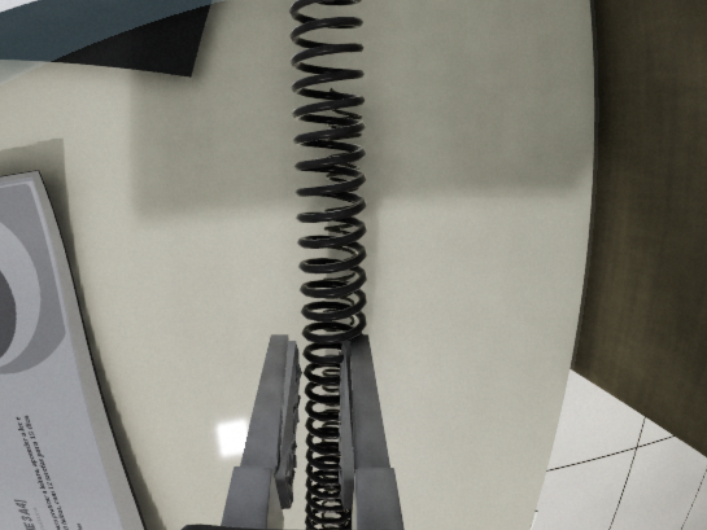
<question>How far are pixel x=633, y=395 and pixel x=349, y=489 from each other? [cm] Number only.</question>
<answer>14.4</answer>
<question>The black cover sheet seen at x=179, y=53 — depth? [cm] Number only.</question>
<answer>14.5</answer>
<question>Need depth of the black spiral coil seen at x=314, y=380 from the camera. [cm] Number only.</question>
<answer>11.4</answer>
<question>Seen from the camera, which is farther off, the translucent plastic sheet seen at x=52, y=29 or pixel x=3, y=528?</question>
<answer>pixel x=3, y=528</answer>
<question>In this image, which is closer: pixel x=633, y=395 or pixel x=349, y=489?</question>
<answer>pixel x=349, y=489</answer>
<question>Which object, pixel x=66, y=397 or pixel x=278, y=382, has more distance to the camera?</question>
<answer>pixel x=66, y=397</answer>
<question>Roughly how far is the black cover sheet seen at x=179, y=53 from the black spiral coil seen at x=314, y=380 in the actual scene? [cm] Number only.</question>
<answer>11.9</answer>
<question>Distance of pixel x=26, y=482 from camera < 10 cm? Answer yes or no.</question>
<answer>No.</answer>
